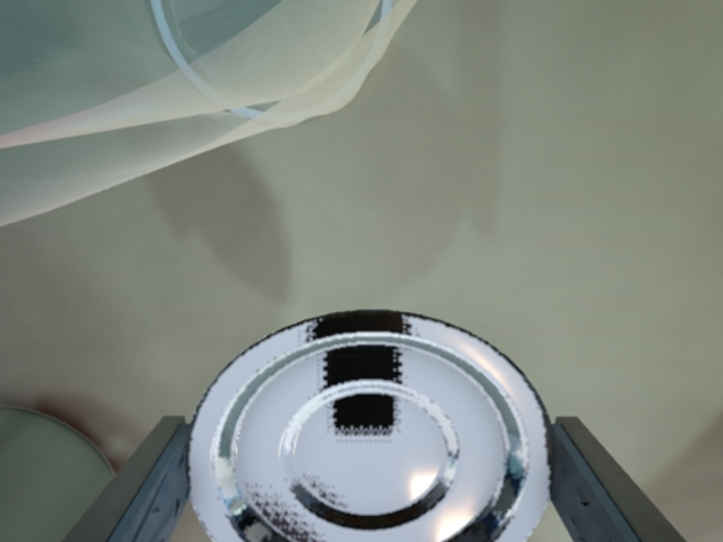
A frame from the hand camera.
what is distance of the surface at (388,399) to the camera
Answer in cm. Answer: 8.6 centimeters
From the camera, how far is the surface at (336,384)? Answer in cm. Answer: 8.3 centimeters
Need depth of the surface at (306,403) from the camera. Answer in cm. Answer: 8.4 centimeters
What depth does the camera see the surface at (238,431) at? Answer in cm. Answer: 8.5 centimeters
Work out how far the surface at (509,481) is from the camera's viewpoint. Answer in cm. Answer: 8.8 centimeters
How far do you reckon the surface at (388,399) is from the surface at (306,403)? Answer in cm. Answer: 1.7 centimeters
